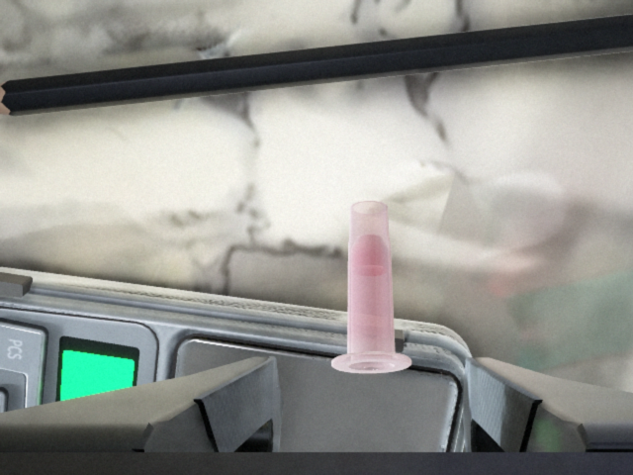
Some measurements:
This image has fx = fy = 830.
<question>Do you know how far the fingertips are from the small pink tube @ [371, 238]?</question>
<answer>around 1.2 inches</answer>
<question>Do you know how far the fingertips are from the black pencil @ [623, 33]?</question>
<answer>around 3.3 inches</answer>
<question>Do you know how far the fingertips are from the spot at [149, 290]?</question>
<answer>around 2.0 inches</answer>
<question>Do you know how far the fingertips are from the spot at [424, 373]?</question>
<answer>around 0.6 inches</answer>
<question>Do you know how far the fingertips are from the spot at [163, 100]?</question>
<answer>around 2.7 inches</answer>
